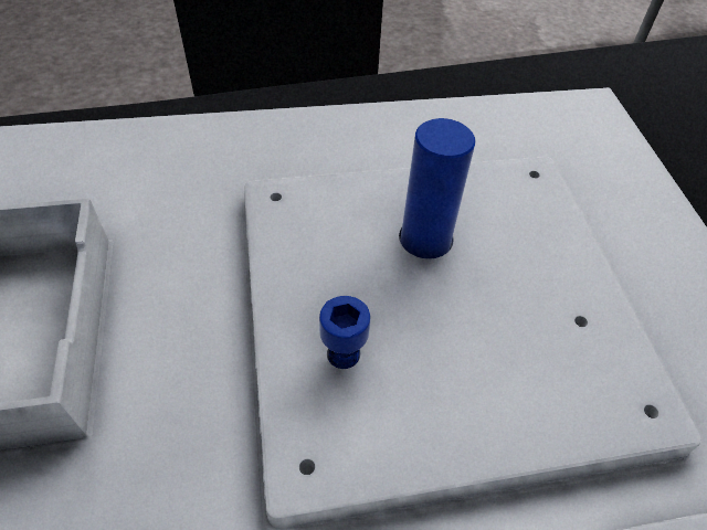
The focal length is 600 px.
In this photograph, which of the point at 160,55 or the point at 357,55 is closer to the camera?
the point at 357,55

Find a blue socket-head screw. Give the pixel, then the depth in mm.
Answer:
(346, 320), 151 mm

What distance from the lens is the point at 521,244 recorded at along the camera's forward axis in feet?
0.615

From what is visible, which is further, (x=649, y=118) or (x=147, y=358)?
(x=649, y=118)

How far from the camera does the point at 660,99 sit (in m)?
0.262

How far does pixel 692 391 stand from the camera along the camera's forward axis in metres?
0.166

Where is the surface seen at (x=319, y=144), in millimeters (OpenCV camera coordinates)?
(-13, -46, 226)

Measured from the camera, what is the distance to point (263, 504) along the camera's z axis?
144 millimetres

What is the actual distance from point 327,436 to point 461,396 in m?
0.036

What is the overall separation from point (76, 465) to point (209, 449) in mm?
32

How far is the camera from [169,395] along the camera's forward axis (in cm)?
16.1

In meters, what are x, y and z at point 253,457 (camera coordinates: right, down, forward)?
(-0.025, 0.049, 0.151)

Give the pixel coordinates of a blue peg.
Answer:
[428, 173]

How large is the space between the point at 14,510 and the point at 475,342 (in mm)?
121

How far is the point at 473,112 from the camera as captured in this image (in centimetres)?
24.2

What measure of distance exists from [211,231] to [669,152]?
185 mm

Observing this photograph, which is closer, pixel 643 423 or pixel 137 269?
pixel 643 423

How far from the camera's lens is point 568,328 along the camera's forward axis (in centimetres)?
16.8

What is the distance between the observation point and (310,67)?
443mm
